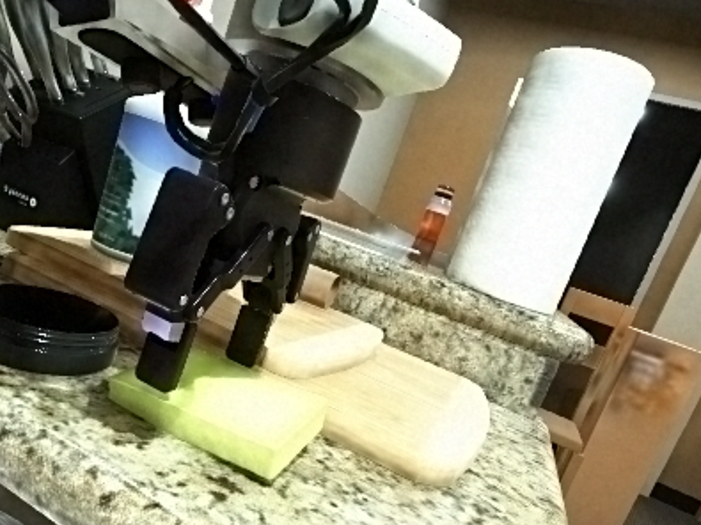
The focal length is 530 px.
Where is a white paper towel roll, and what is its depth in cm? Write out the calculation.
Location: (581, 94)
Endpoints: (491, 297), (600, 49)
Size in the image = √((600 - 491)² + (297 - 49)²) = 271 px
Actual size ≈ 28.1 cm
Distance = focal length · actual size / size in the image = 530 · 28.1 / 271 = 55.0 cm
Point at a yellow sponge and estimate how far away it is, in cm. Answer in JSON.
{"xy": [210, 392], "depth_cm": 31.3}
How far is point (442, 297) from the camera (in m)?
0.63
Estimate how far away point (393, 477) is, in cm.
34.2
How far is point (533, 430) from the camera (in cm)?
56.8
